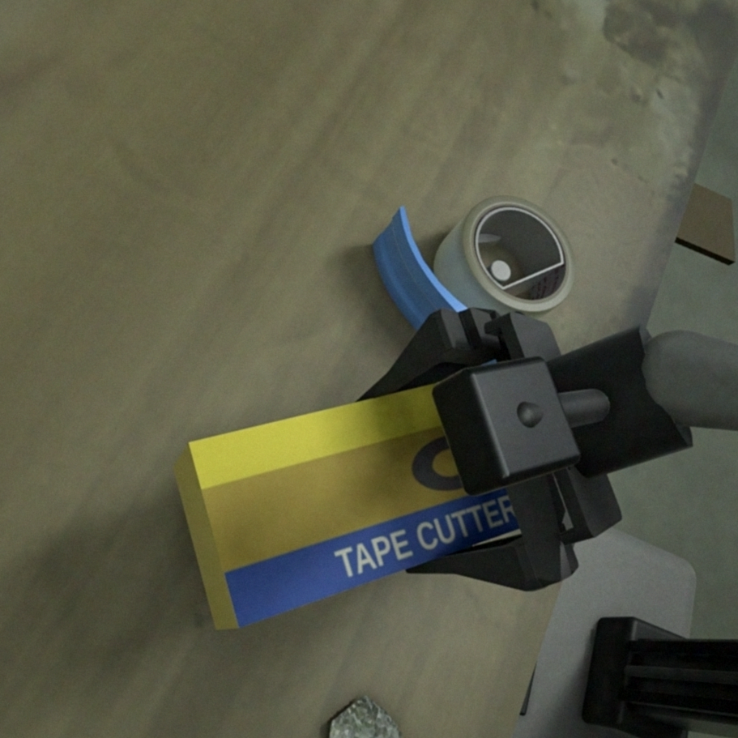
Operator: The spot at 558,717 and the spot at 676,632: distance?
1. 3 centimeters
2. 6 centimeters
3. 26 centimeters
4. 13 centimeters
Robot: 3.
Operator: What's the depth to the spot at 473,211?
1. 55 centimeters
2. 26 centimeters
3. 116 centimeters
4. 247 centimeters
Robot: 1.
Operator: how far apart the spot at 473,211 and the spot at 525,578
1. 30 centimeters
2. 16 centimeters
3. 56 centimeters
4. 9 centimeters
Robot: 1.
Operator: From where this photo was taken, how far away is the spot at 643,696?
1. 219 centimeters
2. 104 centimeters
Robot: 2.
